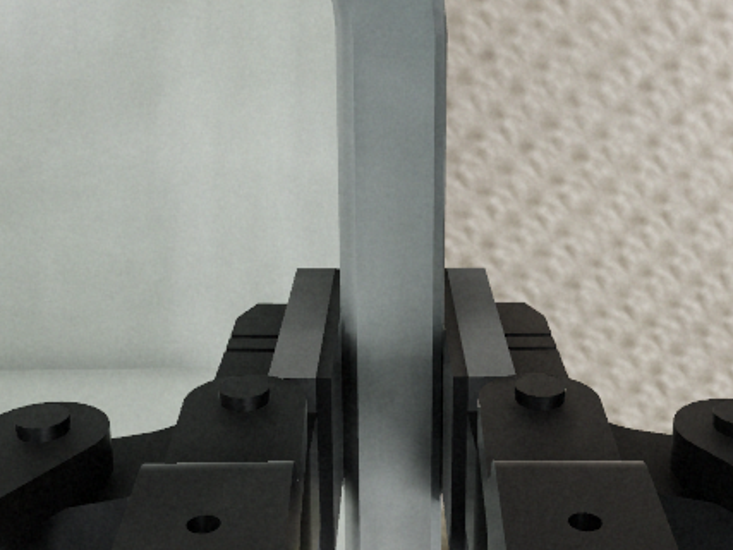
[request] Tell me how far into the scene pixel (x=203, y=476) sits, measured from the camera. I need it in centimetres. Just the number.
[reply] 9.2
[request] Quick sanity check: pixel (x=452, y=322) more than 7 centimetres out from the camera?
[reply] yes
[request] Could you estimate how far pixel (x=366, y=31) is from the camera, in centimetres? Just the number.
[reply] 12.1
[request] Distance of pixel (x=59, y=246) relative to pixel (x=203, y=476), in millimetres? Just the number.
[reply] 212
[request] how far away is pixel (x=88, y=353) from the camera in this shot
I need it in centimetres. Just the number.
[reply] 30.3
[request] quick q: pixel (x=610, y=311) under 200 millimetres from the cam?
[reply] no
